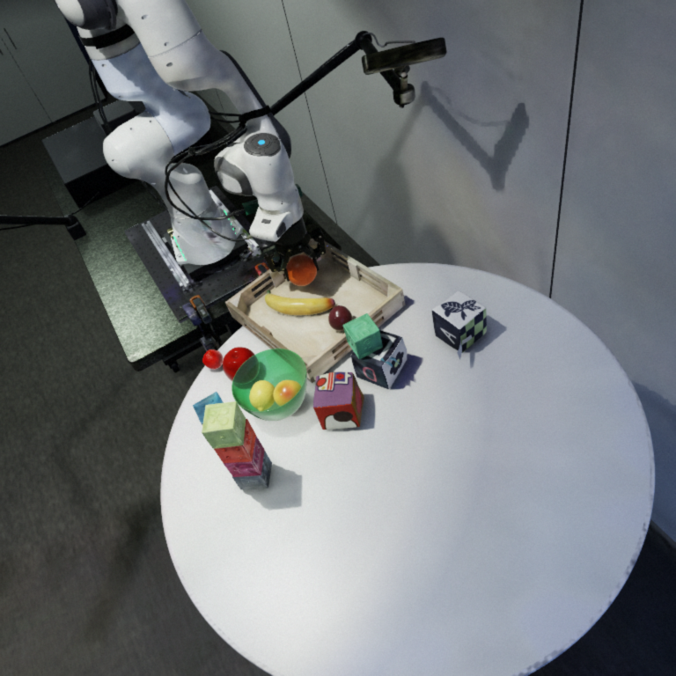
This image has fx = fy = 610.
Question: Which is nearer to us in this shot, the orange near x=297, y=267 or the green block near x=363, y=345?
Answer: the green block

Question: how far away is point x=448, y=451 from the camera in this shot
Round it.
Answer: 1.10 m

Question: Which is the closer of the two, point x=485, y=385 or the yellow block near x=216, y=432?
Answer: the yellow block near x=216, y=432

